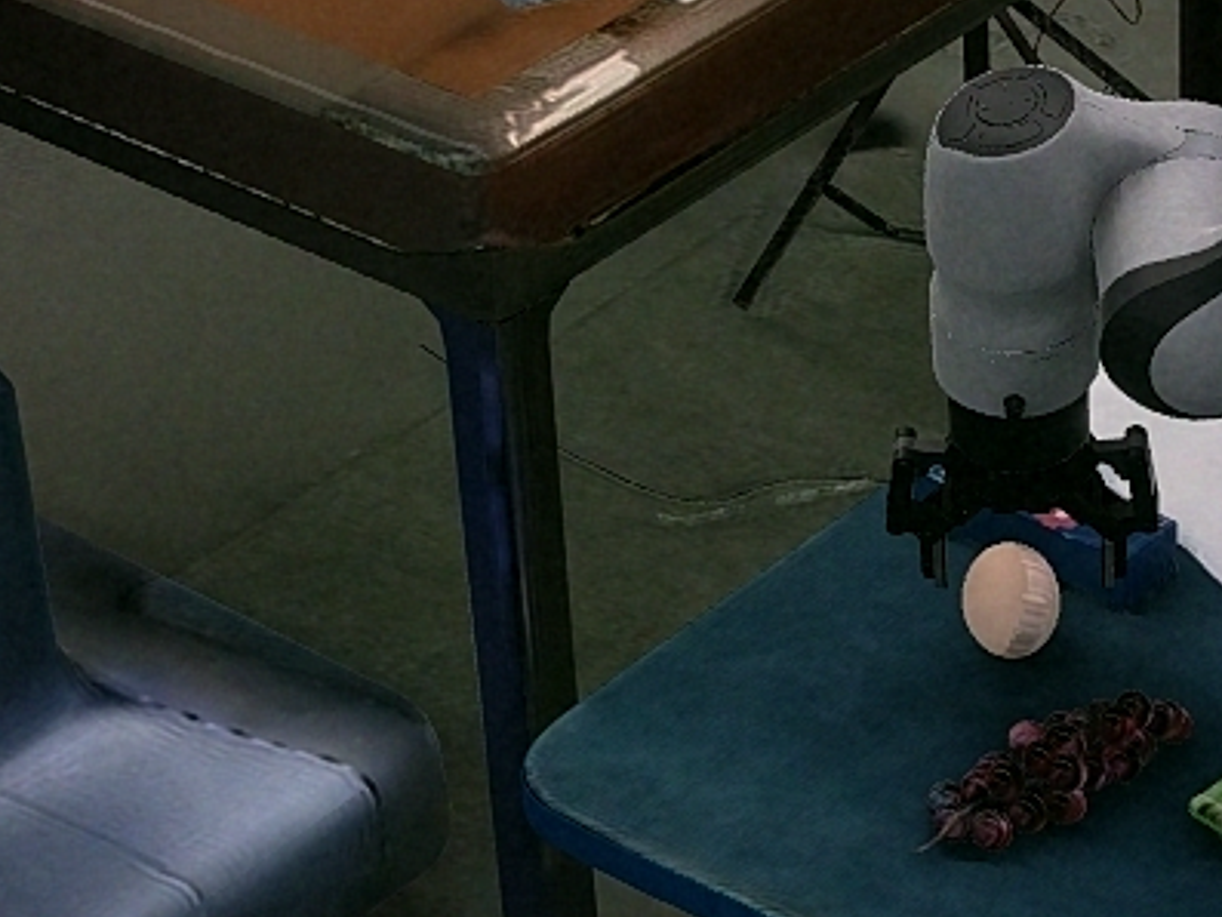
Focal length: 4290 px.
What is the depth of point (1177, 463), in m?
2.538
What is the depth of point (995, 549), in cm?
237.0
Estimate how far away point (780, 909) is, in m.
2.214
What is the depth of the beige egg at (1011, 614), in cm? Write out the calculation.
Physical size ≈ 6.4 cm
Opposite edges: (1011, 542), (1011, 658)
Size in the image = 658 - 542 = 116 px
Depth = focal length * physical size / size in the image = 4290 * 6.4 / 116 = 236.7 cm
